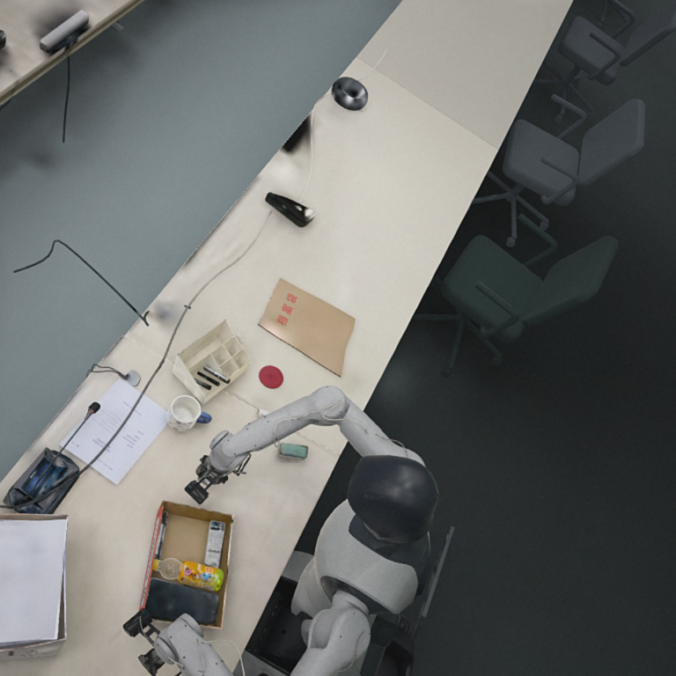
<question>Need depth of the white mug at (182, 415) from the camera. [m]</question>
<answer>2.51</answer>
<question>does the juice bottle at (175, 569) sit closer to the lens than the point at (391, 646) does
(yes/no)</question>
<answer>Yes.</answer>
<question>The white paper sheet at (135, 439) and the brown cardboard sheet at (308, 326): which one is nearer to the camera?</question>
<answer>white paper sheet</answer>
